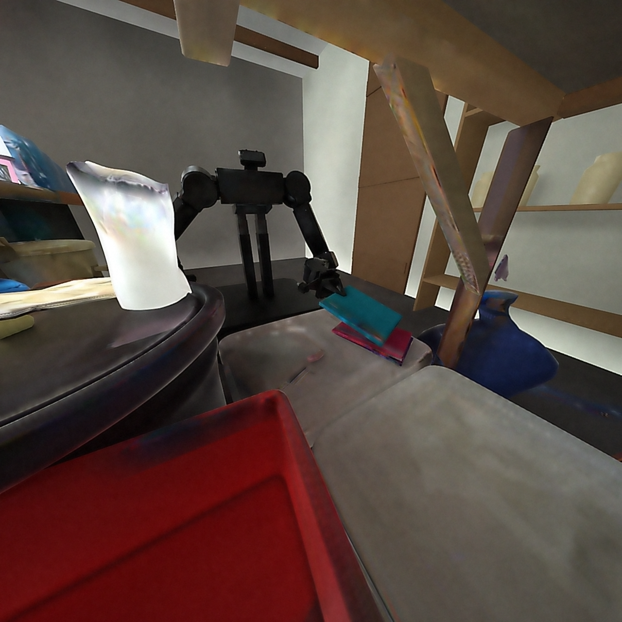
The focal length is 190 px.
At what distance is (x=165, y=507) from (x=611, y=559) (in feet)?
1.637

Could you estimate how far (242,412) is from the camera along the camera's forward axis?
0.687 ft

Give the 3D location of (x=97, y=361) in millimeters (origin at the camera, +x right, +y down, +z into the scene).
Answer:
(-252, 60, 229)

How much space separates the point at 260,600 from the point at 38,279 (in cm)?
192.5

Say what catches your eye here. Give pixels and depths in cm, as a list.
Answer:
- teal notebook (375, 319): 52.8 cm
- flat cream wrinkled sheet (22, 299): 29.6 cm

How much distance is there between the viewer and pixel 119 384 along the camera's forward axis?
186 millimetres

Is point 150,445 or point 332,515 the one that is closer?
point 332,515

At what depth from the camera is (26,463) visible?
14.6 cm

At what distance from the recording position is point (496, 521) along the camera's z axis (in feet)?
0.797

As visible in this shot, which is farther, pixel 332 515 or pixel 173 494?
pixel 173 494

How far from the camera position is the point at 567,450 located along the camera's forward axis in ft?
1.022

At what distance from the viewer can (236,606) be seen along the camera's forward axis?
0.187 meters

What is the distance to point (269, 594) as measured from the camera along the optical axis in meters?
0.193

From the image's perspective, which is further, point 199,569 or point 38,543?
point 199,569

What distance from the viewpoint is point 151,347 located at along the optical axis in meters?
0.249

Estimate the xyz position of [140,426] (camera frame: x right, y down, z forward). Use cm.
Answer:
(-20.5, 13.8, 23.2)

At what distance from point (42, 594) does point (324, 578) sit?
11.07 inches

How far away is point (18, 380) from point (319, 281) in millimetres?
575
